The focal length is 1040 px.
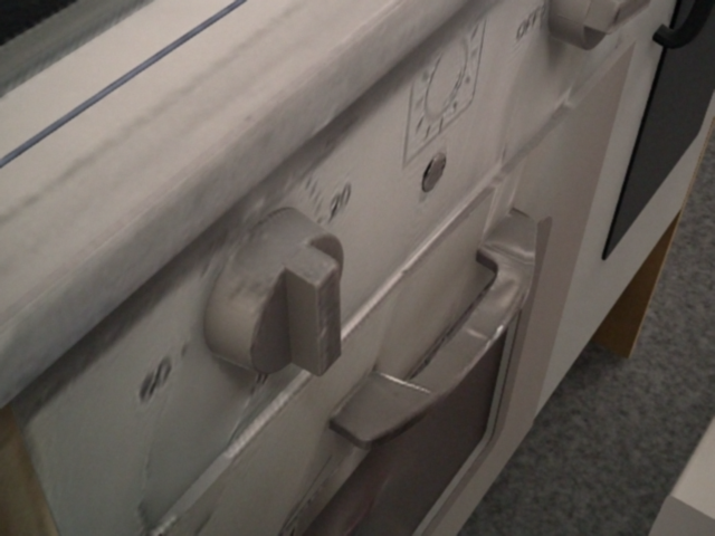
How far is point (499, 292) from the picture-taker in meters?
0.382

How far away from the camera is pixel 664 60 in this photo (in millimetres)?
539

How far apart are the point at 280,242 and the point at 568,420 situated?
745mm

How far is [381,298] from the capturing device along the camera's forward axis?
33.8 centimetres

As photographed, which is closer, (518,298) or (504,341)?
(518,298)

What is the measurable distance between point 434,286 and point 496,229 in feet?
0.154

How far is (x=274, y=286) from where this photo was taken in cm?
24.0

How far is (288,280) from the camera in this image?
0.243 meters

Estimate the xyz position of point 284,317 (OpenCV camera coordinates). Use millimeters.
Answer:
(-18, 12, 252)

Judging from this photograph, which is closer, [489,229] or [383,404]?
[383,404]

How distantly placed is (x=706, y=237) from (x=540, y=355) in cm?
59.1

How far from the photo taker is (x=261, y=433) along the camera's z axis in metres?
0.298

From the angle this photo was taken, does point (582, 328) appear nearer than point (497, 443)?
No

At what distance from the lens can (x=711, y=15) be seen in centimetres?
59.0

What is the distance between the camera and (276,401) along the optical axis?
0.305m

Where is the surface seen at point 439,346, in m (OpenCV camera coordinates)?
(0.032, 0.031, 0.409)

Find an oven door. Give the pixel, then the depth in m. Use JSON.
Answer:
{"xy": [421, 470], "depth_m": 0.494}

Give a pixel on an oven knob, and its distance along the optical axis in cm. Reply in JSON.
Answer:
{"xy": [291, 281], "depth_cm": 24.3}

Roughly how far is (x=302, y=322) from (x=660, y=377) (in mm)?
794
